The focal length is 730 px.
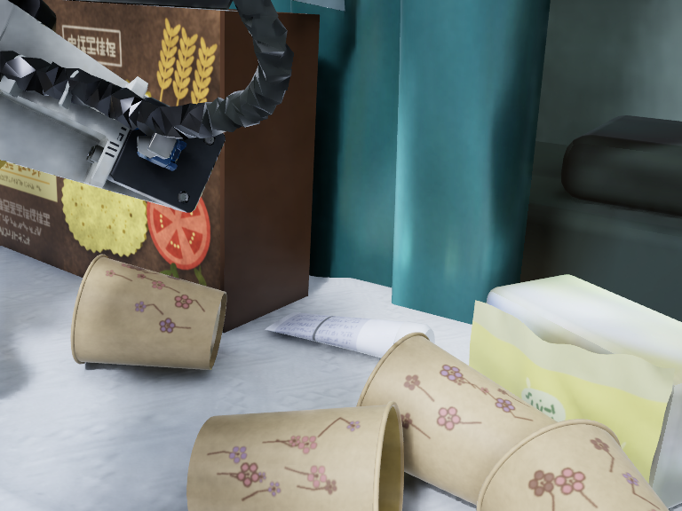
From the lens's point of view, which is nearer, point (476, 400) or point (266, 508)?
point (266, 508)

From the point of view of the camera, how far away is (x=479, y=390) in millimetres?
347

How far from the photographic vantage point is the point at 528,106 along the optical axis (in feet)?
1.747

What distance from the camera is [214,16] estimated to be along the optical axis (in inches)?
18.16

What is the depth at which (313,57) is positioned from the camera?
0.538 meters

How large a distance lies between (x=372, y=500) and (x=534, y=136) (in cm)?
36.6

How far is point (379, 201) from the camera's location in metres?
0.632

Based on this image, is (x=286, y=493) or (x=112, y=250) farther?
(x=112, y=250)

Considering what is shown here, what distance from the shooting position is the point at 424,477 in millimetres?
352

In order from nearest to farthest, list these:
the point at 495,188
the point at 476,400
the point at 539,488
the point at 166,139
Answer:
the point at 166,139 → the point at 539,488 → the point at 476,400 → the point at 495,188

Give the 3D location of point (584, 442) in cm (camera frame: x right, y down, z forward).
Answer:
(9.8, 7.5, 29.4)

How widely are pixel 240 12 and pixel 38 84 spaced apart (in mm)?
80

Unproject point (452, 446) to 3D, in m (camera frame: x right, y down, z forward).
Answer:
(0.051, 0.088, 0.336)

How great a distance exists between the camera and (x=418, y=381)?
0.351 metres

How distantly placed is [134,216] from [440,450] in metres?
0.320

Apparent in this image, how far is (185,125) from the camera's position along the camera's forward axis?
21.0cm

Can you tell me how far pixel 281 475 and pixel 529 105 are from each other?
351 mm
